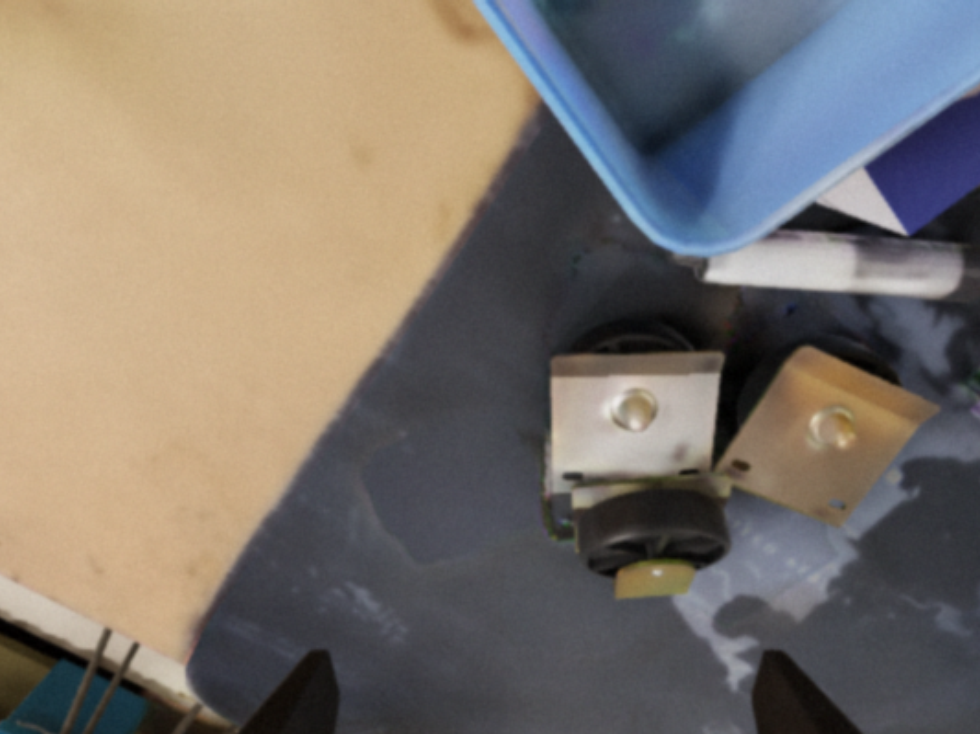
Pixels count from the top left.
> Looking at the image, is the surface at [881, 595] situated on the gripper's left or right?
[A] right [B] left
A
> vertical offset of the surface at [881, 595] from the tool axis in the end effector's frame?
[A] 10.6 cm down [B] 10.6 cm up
A
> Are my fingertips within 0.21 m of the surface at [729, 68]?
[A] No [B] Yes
B
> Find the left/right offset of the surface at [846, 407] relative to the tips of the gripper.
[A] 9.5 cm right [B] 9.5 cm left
A
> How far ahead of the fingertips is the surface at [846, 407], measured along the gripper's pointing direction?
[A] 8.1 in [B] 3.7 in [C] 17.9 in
B
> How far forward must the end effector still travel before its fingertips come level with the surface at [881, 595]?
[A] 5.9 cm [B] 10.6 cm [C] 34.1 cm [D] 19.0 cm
B
